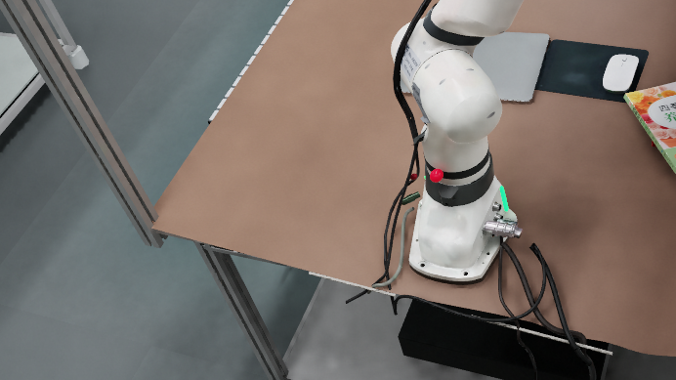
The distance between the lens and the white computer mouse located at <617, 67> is 176 cm.
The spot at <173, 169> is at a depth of 299 cm.
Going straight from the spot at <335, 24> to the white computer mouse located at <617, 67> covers 69 cm.
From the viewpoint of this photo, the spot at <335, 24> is 211 cm away.
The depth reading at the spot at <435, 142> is 139 cm.
